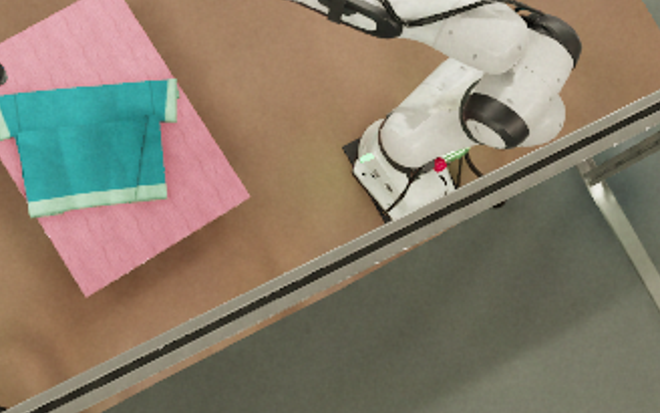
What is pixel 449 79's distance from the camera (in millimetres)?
2171

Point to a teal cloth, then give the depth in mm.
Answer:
(123, 138), 2323 mm

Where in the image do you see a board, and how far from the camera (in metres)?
(192, 194), 2.344 metres

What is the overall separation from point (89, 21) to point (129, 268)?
48.5 cm

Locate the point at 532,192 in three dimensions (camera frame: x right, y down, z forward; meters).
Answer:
(0.536, -0.038, 3.372)

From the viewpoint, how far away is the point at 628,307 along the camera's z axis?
3361 millimetres

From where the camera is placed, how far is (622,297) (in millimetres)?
3364

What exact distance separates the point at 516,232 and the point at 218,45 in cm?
115.8

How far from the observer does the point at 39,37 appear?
2344 millimetres

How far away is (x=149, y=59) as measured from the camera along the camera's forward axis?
2380 mm

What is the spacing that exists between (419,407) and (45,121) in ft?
4.39

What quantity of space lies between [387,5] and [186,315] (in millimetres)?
857

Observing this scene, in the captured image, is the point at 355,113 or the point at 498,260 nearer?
the point at 355,113

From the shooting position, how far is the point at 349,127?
2.54m

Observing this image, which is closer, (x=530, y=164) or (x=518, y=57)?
(x=530, y=164)

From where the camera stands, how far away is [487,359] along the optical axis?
325.2 centimetres

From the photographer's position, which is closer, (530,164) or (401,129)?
(530,164)

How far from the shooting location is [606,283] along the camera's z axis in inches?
132.38

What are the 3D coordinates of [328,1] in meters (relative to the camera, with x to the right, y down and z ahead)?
(-0.001, -0.296, 1.806)
